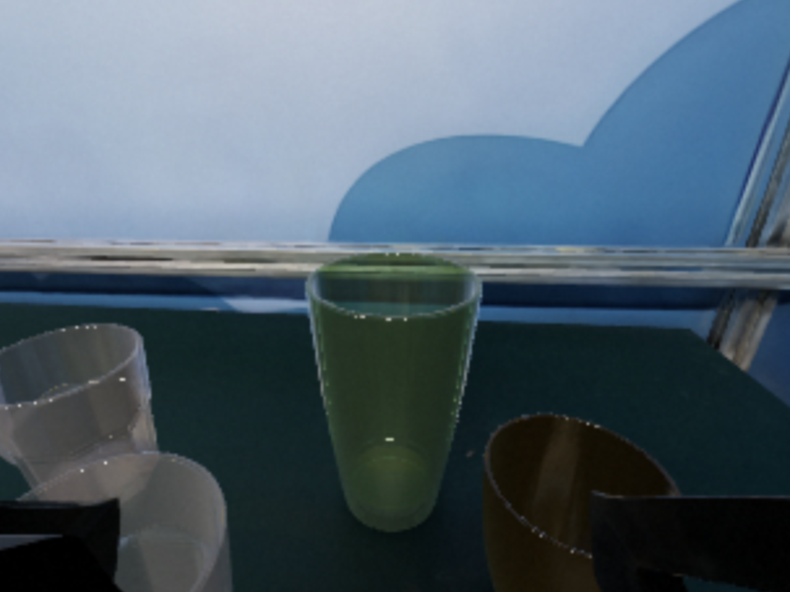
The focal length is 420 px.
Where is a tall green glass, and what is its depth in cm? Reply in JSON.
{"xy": [384, 366], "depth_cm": 17.2}
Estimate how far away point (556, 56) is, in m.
0.369
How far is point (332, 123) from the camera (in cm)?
40.2
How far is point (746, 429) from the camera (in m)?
0.301
